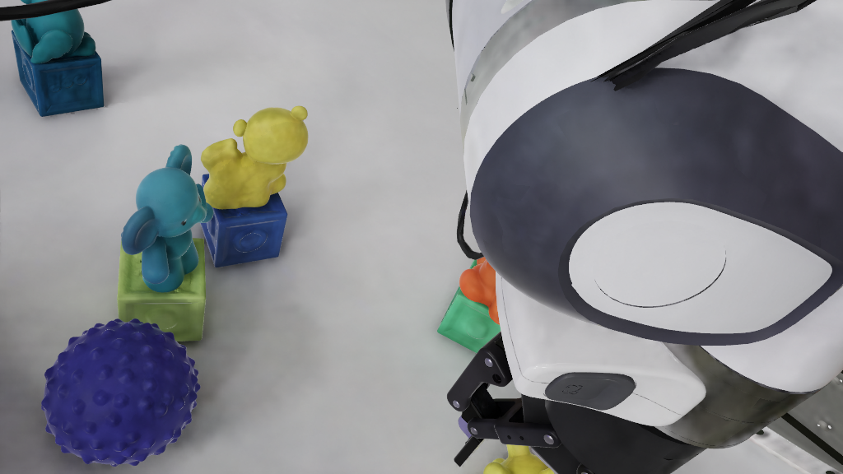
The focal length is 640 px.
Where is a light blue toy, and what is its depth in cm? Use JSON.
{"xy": [170, 252], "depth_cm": 40.4}
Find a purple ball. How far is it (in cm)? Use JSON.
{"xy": [119, 368], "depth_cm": 34.8}
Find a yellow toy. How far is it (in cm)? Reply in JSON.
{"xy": [233, 178], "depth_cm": 46.7}
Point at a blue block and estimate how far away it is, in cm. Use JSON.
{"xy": [248, 241], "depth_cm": 50.6}
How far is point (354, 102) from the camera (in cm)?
71.4
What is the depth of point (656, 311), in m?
0.174
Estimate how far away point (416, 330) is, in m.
0.530
